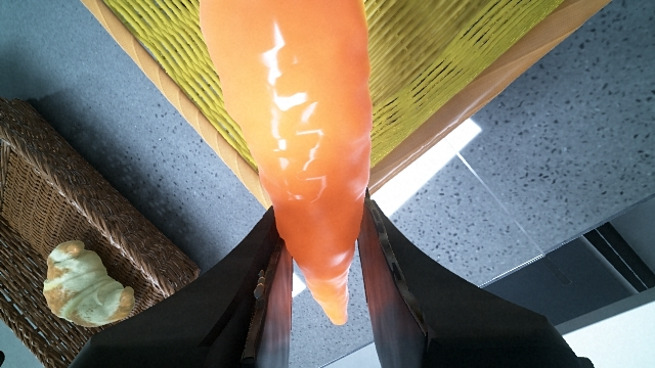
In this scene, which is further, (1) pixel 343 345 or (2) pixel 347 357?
(2) pixel 347 357

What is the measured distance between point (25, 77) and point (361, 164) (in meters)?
0.41

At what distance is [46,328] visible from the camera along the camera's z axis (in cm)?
35.0

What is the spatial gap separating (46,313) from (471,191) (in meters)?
0.47

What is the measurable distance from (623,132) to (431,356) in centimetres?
20.7

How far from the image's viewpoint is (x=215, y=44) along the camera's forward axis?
6.5cm

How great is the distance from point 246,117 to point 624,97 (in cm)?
21.0

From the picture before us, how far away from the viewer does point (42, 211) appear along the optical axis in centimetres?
34.1

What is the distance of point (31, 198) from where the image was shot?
341 millimetres

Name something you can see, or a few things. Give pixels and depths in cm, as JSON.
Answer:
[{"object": "toy carrot", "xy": [287, 111], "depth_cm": 6.7}]

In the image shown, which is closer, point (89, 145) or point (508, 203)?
point (508, 203)

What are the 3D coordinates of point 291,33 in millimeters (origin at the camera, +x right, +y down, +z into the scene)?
(-7, -29, 59)

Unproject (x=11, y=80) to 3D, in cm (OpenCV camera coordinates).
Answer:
(-33.3, -10.9, 32.1)

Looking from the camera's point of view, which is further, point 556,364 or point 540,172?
point 540,172

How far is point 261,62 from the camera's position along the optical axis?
2.45 inches

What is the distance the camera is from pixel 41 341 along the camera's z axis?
13.37 inches

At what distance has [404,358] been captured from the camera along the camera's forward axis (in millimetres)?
61

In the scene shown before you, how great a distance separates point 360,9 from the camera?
0.221 ft
